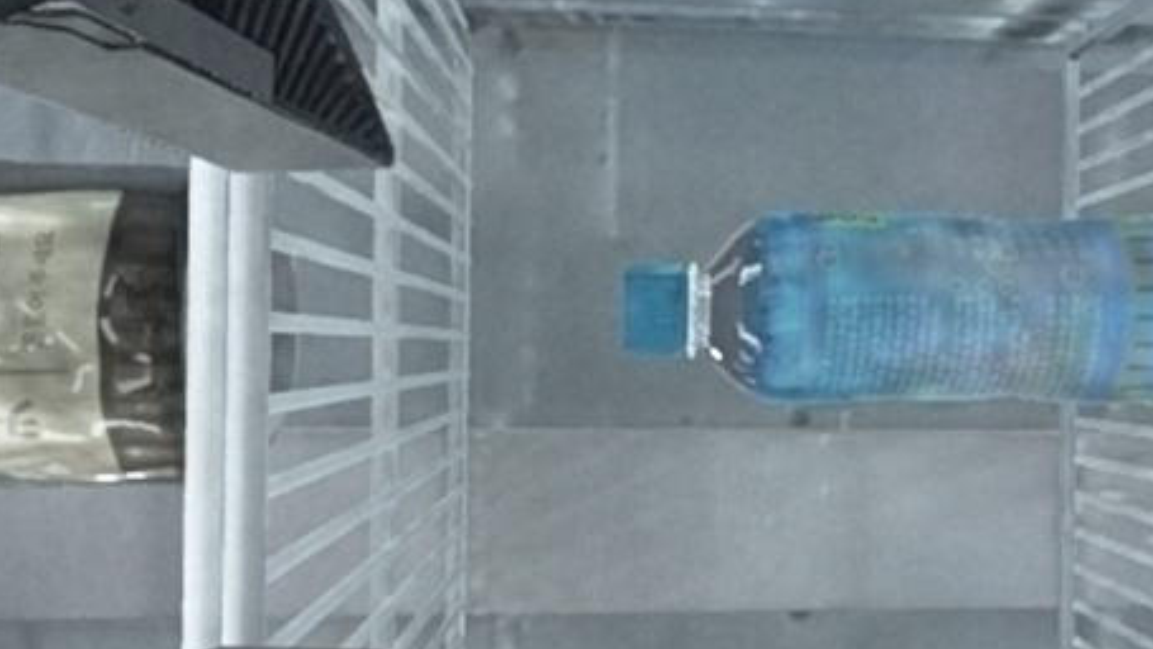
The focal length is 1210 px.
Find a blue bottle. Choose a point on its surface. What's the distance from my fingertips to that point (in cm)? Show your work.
Where the fingertips would meet: at (334, 406), depth ≈ 19.1 cm
Blue bottle: at (900, 340), depth ≈ 39.1 cm
Forward = object depth − fingertip depth = 39.1 − 19.1 = 20.0 cm
Right of the fingertips ≈ 11.3 cm
Down from the fingertips ≈ -0.9 cm
Total distance = √(forward² + right² + down²) = √(20.0² + 11.3² + (-0.9)²) = 23.0 cm
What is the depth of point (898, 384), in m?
0.401
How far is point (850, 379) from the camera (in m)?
0.397
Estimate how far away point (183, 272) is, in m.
0.221
